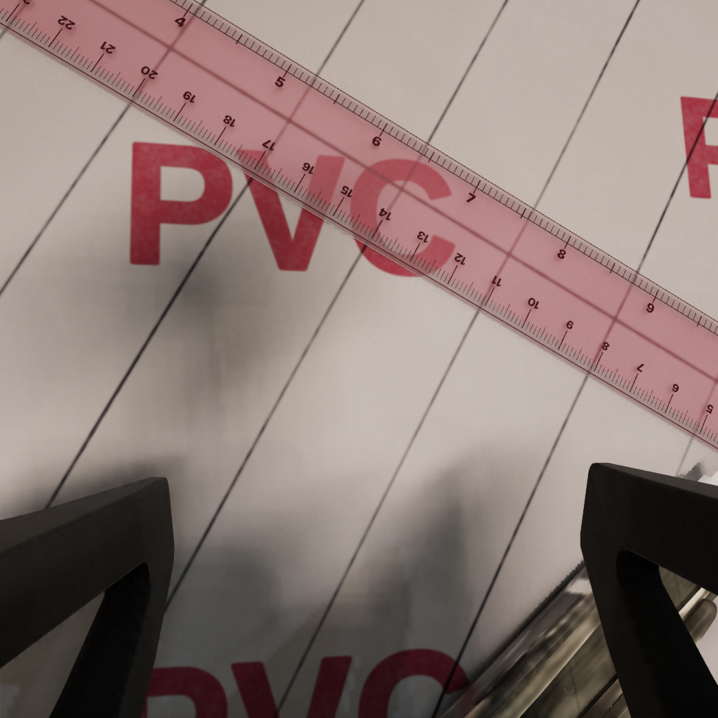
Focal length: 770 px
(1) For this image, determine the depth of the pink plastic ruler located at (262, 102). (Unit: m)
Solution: 0.173m
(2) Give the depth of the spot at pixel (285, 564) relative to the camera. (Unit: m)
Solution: 0.157m
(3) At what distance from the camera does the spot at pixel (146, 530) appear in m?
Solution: 0.101m
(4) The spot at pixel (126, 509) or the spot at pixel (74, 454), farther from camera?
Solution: the spot at pixel (74, 454)
